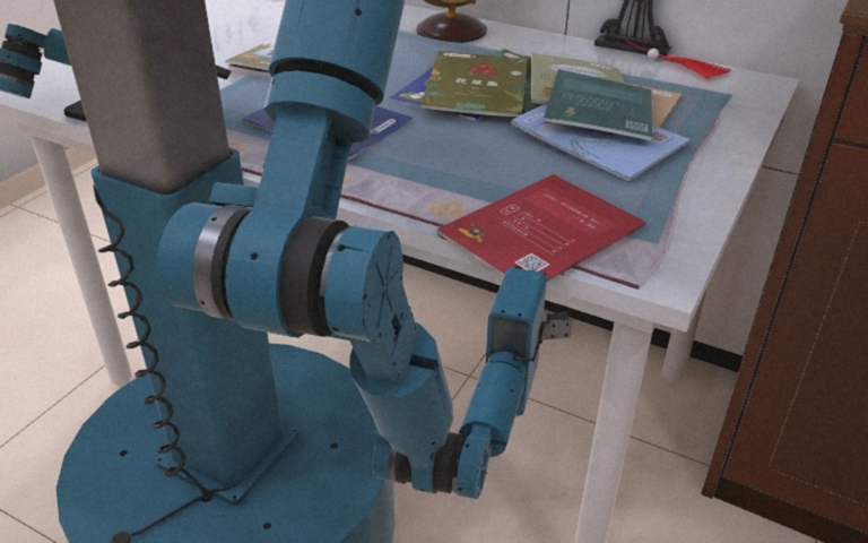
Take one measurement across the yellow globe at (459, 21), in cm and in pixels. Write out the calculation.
Real span ≈ 12.2 cm
Edge pixels: (422, 21), (480, 21)
Span in pixels = 480 - 422 = 58 px
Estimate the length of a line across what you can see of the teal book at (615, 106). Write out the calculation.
Real span ≈ 16.9 cm
Edge pixels: (550, 95), (651, 112)
Span in pixels = √((651 - 550)² + (112 - 95)²) = 102 px
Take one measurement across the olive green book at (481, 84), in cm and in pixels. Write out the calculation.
Real span ≈ 16.9 cm
Edge pixels: (428, 79), (524, 88)
Span in pixels = √((524 - 428)² + (88 - 79)²) = 96 px
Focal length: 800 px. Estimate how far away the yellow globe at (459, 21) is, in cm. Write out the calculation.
Depth = focal length × real span / span in pixels = 800 × 12.2 / 58 = 168.3 cm
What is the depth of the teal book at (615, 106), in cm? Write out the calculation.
Depth = focal length × real span / span in pixels = 800 × 16.9 / 102 = 132.5 cm
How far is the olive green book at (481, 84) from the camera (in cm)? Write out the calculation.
Depth = focal length × real span / span in pixels = 800 × 16.9 / 96 = 140.8 cm
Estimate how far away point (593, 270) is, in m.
1.005
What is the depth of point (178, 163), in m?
0.977
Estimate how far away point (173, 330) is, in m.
1.121
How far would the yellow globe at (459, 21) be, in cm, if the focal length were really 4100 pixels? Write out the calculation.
Depth = focal length × real span / span in pixels = 4100 × 12.2 / 58 = 862.4 cm
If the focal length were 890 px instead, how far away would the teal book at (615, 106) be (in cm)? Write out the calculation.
Depth = focal length × real span / span in pixels = 890 × 16.9 / 102 = 147.5 cm
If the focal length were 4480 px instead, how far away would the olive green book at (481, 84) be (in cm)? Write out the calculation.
Depth = focal length × real span / span in pixels = 4480 × 16.9 / 96 = 788.7 cm
